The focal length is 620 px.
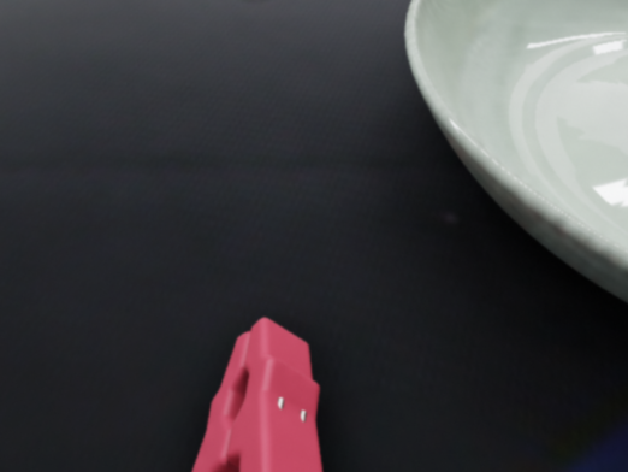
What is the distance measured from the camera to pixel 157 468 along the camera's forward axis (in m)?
0.110

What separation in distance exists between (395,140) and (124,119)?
78 millimetres

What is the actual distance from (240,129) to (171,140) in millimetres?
19

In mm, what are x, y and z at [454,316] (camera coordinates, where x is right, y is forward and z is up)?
(30, 131, -17)

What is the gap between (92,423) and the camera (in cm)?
11.7

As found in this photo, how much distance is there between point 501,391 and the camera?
118 mm

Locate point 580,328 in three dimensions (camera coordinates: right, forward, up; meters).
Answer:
(0.056, 0.128, -0.019)

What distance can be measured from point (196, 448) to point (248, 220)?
0.057 metres

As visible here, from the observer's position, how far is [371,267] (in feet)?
0.462

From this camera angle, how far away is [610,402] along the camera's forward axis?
11.6 centimetres

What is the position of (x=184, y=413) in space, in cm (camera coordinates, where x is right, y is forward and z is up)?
(-2.3, 11.7, -3.2)

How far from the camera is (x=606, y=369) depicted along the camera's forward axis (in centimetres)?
12.1

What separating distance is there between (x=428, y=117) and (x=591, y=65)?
0.066m

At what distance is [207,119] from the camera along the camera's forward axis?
0.597ft

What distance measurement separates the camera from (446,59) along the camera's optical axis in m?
0.173

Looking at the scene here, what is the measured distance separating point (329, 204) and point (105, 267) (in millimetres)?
54

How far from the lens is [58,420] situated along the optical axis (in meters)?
0.117

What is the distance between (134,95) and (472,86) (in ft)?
0.332
